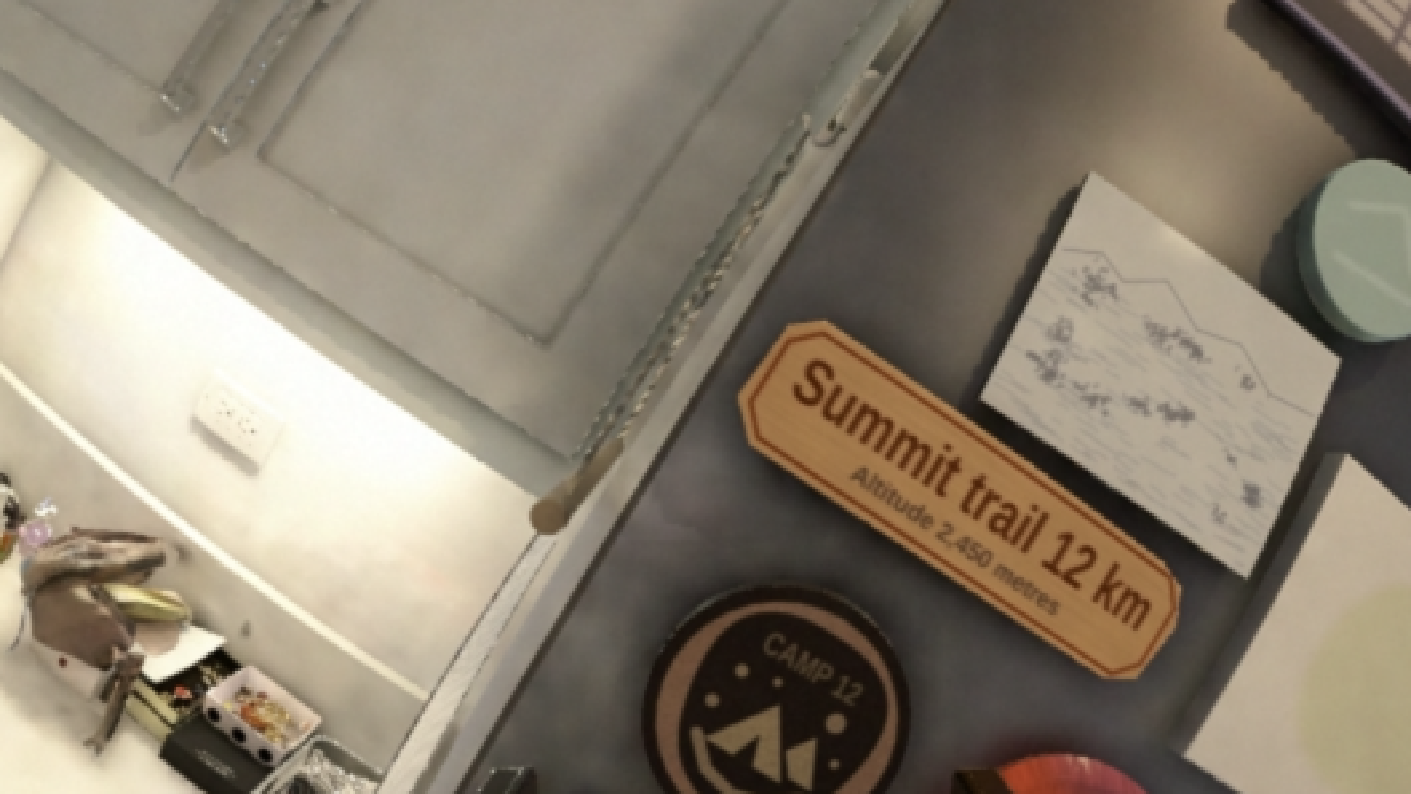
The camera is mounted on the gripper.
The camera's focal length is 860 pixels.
> At what distance from the camera does the white fridge magnet located at (1310, 723) appear? Measure in centimeters. Leave out the unit.
17.7
> 5 cm: is the plaque fridge magnet located at (1022, 544) wider than that?
No
> Using depth, how far is the plaque fridge magnet located at (1022, 544) from the rectangular fridge magnet located at (1390, 36)? Measure in centimeters. Leave out the unit.
18.9
